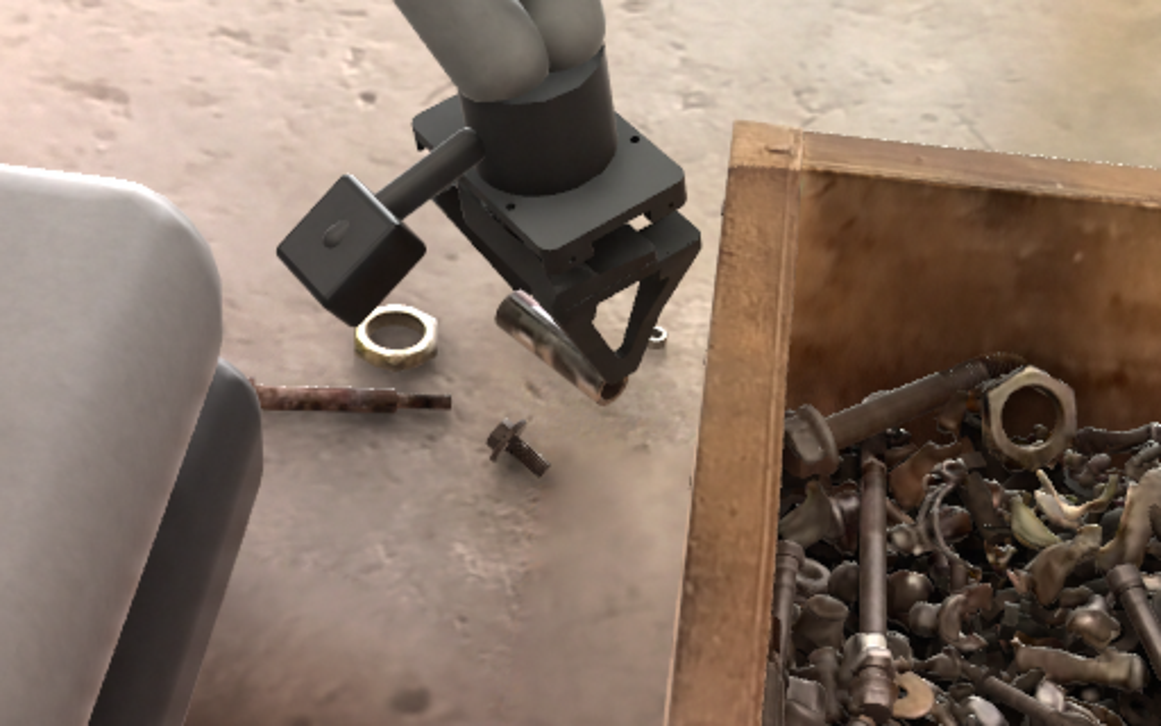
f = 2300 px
A gripper closing on the large hex nut at 1032,461 needs an opening of about 0.033m.
Comparing the large hex nut at 1032,461 and the short dark bolt at 529,457, the more distant object is the short dark bolt.
